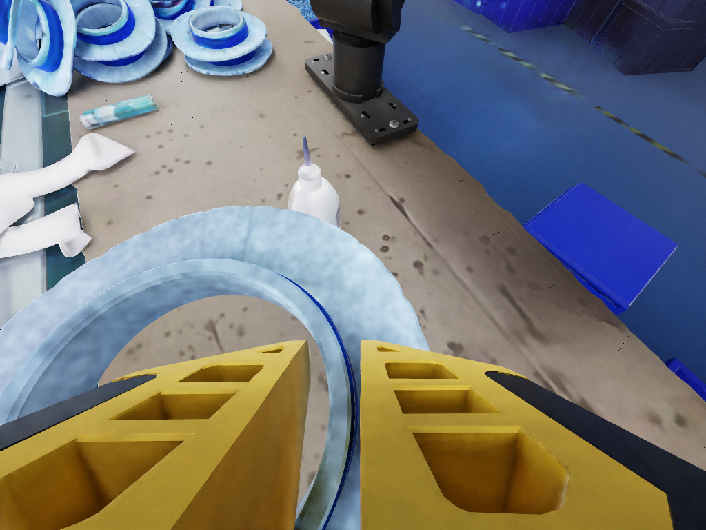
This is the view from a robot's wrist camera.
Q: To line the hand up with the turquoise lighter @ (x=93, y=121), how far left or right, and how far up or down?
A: 30.9 cm to the left and 11.3 cm up
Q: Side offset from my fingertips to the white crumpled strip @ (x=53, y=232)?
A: 27.1 cm to the left
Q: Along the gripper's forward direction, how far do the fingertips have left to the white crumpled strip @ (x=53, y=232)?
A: 17.9 cm
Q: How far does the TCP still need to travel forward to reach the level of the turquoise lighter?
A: 29.5 cm
